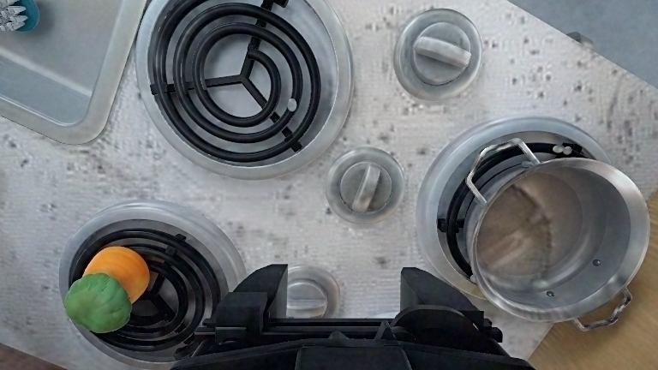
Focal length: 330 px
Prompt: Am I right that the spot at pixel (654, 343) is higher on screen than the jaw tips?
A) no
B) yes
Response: A

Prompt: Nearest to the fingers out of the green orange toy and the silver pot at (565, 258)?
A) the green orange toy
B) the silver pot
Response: A

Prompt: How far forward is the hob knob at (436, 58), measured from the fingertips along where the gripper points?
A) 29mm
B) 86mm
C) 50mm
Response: C

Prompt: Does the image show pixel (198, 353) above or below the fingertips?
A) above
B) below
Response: B

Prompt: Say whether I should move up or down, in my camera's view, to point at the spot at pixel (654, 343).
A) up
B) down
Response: B

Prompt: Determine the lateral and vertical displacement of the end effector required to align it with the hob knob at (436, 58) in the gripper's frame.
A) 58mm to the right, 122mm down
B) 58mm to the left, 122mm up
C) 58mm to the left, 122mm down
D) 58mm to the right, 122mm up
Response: D

